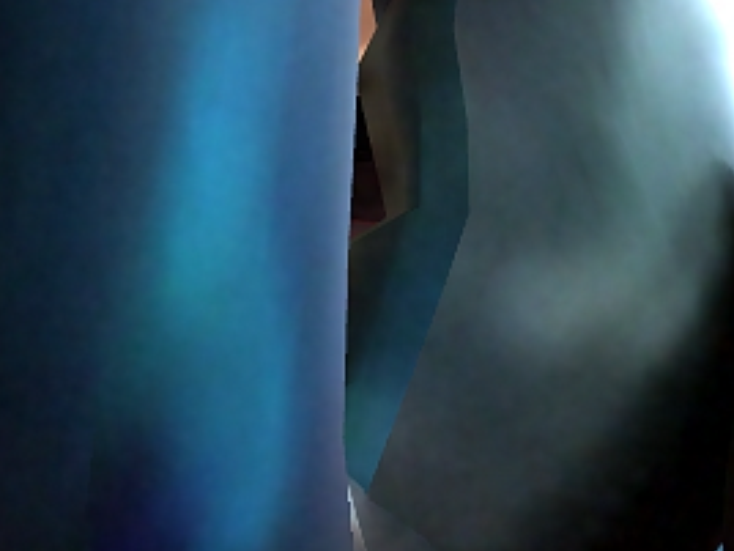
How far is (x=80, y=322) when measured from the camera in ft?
0.144

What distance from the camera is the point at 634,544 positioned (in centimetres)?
6.3

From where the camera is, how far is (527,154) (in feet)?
0.201

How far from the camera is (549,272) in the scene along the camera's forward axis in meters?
0.059

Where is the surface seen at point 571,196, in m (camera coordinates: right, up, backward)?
(0.006, 0.002, -0.061)

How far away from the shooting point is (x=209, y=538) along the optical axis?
0.046 m

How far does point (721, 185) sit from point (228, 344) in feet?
0.088

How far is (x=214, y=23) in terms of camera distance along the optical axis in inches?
1.75

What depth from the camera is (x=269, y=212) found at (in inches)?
1.78

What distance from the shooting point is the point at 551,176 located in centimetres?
6.1

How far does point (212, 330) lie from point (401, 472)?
1.3 cm

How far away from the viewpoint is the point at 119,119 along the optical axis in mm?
44

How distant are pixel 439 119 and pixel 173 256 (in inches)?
0.75

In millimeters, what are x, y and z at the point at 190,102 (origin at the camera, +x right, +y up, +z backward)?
(-4, 4, -44)

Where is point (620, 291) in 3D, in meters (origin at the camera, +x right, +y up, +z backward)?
(0.008, 0.000, -0.060)
